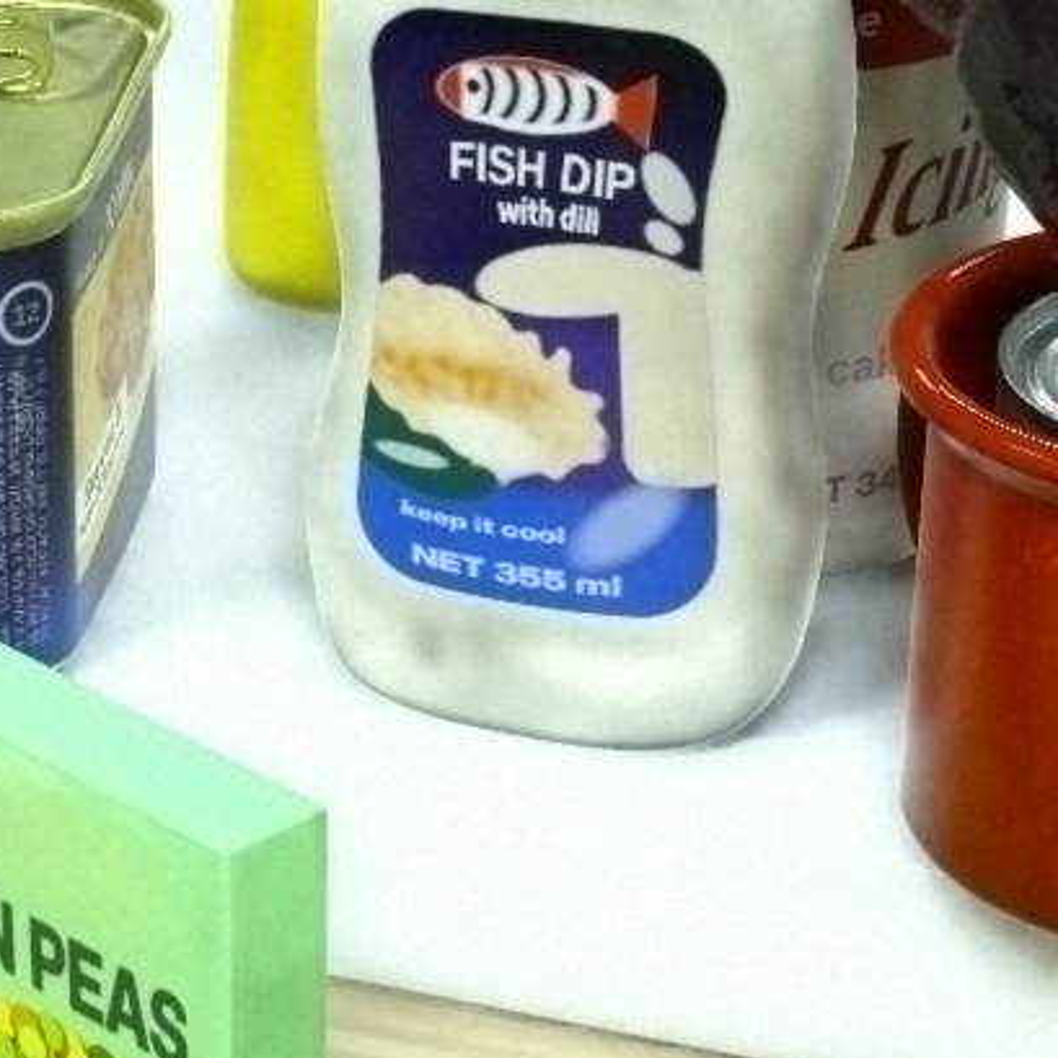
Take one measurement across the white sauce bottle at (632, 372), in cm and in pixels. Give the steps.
Actual size: about 7.2 cm
Edges: (331, 364), (814, 377)
Apparent size = sqrt((814 - 331)^2 + (377 - 364)^2) = 483 px
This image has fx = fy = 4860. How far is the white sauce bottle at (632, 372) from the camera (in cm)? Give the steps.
Distance from the camera = focal length * actual size / apparent size = 4860 * 7.2 / 483 = 72.4 cm
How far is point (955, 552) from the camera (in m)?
0.68
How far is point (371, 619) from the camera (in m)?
0.75
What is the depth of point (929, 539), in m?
0.69
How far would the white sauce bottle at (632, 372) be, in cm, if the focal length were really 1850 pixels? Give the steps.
Distance from the camera = focal length * actual size / apparent size = 1850 * 7.2 / 483 = 27.6 cm
